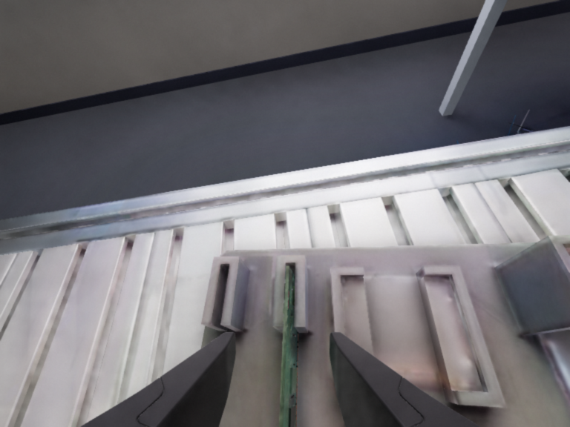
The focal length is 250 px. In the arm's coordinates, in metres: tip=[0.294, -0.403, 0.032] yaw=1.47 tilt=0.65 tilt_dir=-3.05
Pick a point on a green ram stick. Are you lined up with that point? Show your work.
Green ram stick: at (291, 367)
Going straight down, the gripper lands at: (285, 347)
Offset right in the picture ≈ 0.001 m
Offset up in the picture ≈ -0.007 m
Picture right, in the arm's axes = (cos(yaw), sin(yaw)) = (cos(1.47), sin(1.47)) = (0.101, 0.995)
Picture up, in the arm's axes = (-sin(yaw), cos(yaw)) = (-0.995, 0.101)
Move = offset right × picture right + offset up × picture up = 0.001 × (0.101, 0.995) + (-0.007) × (-0.995, 0.101) = (0.007, 0.000) m
Goal = tip + move = (0.294, -0.403) + (0.007, 0.000) = (0.301, -0.403) m
Length of the move = √(0.007² + 0.000²) = 0.007 m
Lined up (within 0.02 m)? 0.007 < 0.02, so yes
